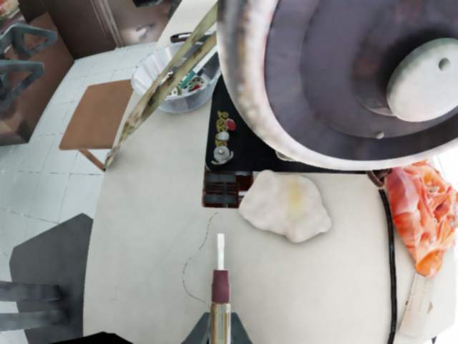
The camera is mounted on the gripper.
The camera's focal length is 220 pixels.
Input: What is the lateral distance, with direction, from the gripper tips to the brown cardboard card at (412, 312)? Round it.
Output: right by 7 inches
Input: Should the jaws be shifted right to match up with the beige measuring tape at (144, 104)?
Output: no
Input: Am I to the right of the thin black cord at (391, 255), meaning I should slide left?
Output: no
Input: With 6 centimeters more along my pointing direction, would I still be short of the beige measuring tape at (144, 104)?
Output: no
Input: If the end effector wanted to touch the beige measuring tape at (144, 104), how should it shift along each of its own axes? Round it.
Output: left by 2 inches / up by 5 inches / forward by 2 inches
